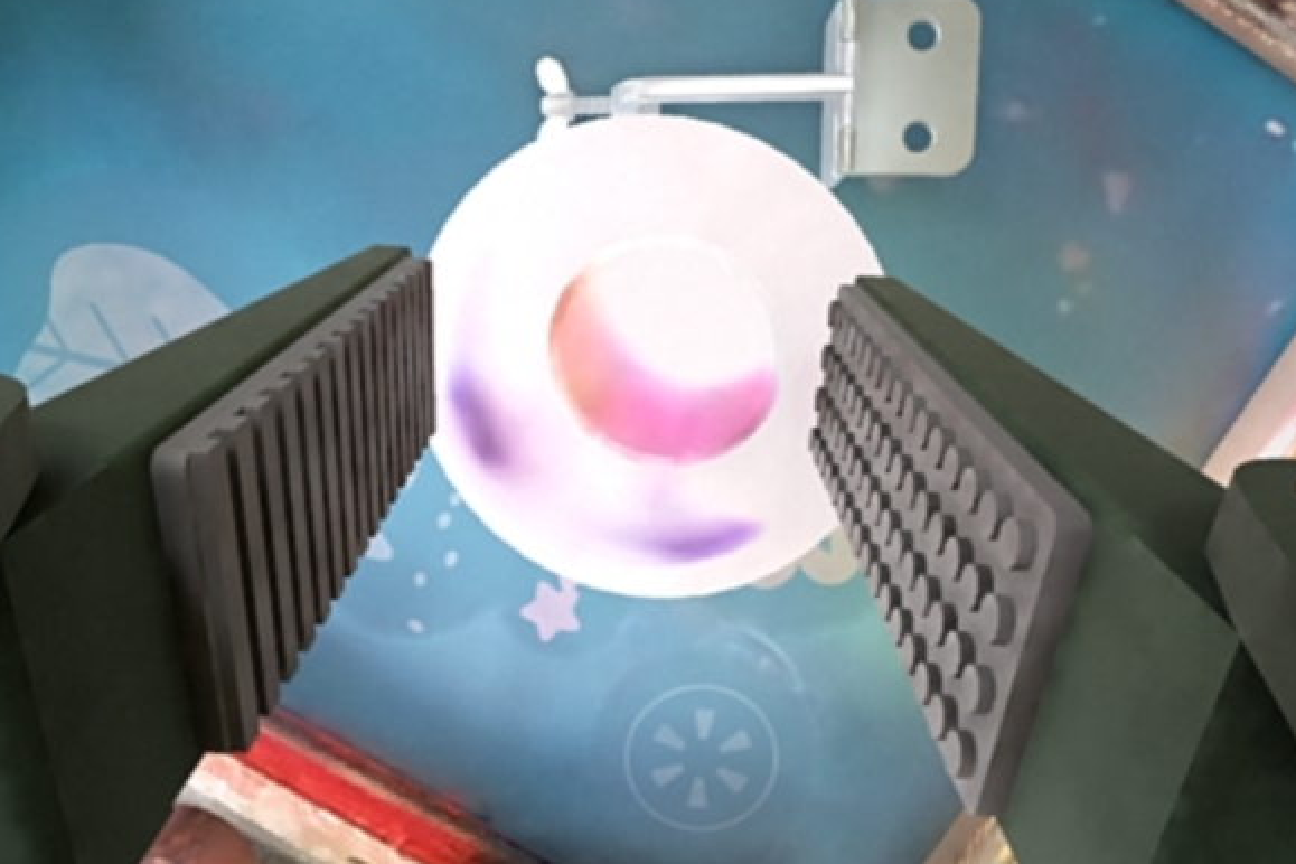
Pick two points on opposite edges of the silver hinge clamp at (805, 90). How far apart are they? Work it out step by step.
Actual size ≈ 14.4 cm
Edges: (544, 90), (978, 90)
Apparent size = 978 − 544 = 434 px
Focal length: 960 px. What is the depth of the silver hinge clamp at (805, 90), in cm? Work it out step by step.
Depth = focal length × actual size ÷ apparent size = 960 × 14.4 ÷ 434 = 31.9 cm
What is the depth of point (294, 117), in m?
0.344
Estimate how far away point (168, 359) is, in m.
0.068
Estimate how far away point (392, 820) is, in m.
0.356
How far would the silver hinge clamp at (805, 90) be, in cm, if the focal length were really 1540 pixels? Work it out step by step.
Depth = focal length × actual size ÷ apparent size = 1540 × 14.4 ÷ 434 = 51.1 cm
